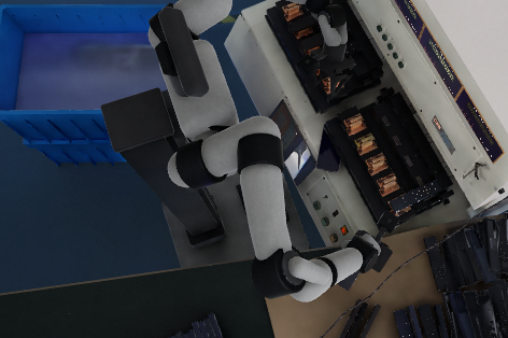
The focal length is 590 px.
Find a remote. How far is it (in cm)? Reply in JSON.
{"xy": [471, 240], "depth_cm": 163.8}
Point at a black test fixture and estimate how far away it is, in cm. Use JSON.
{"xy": [378, 163], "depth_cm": 171.3}
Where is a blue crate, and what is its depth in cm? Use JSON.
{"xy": [4, 80], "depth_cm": 202.8}
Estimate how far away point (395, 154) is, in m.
1.768
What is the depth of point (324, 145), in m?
1.835
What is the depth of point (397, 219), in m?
1.467
